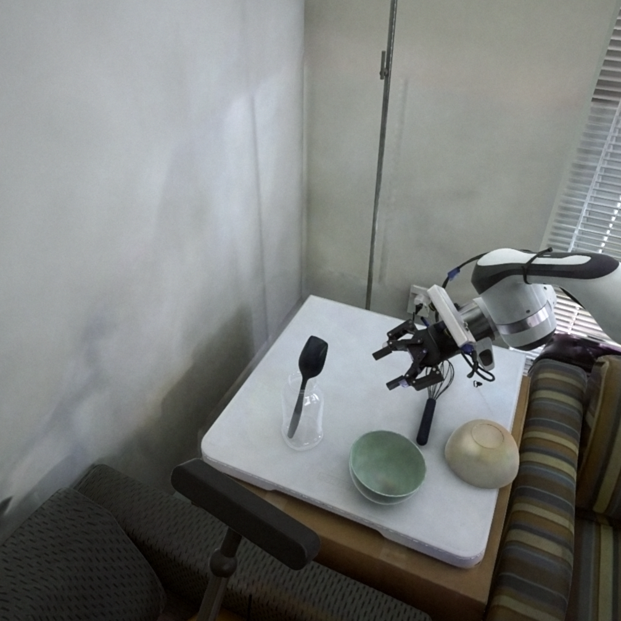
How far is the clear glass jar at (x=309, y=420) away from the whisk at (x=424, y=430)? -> about 25.8 cm
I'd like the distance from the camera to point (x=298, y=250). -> about 202.8 cm
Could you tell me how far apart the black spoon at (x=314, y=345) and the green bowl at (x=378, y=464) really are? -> about 28.4 cm
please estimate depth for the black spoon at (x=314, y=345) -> about 110.4 cm
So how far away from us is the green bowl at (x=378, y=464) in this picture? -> about 115.8 cm
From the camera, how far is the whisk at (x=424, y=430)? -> about 120.8 cm
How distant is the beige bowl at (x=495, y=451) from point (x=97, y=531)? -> about 75.3 cm
